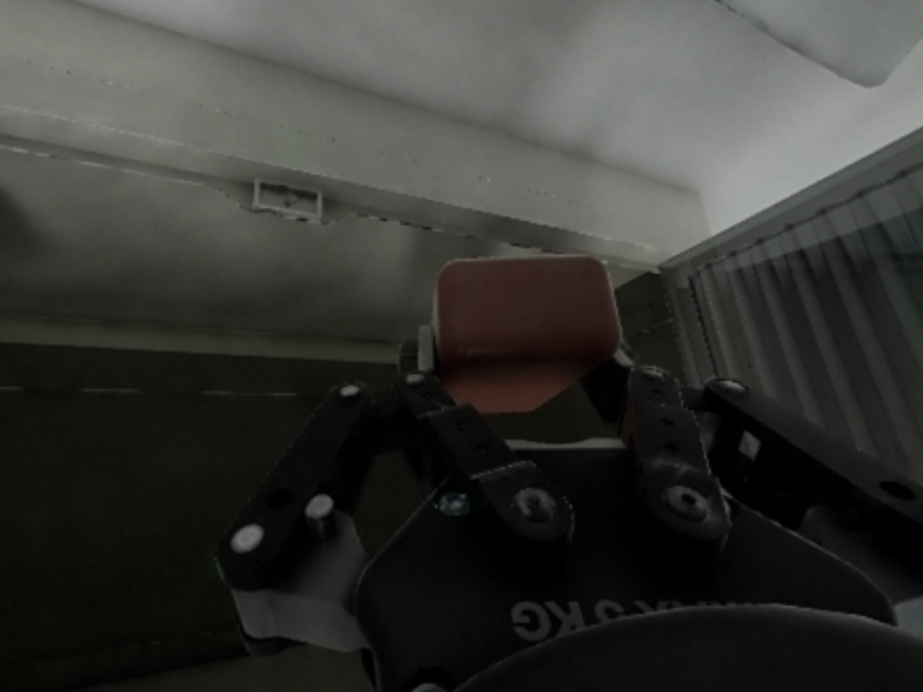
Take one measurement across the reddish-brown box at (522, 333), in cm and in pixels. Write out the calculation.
Real span ~ 5.4 cm
Edges: (435, 338), (622, 329)
Span in pixels = sqrt((622 - 435)**2 + (338 - 329)**2) = 187 px
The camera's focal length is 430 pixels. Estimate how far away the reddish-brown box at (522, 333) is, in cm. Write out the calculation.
Depth = focal length * real span / span in pixels = 430 * 5.4 / 187 = 12.4 cm
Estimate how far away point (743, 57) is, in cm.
16.5
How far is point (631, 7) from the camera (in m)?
0.144
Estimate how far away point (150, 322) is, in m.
0.368
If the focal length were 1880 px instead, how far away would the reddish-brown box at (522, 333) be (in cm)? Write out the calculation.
Depth = focal length * real span / span in pixels = 1880 * 5.4 / 187 = 54.3 cm
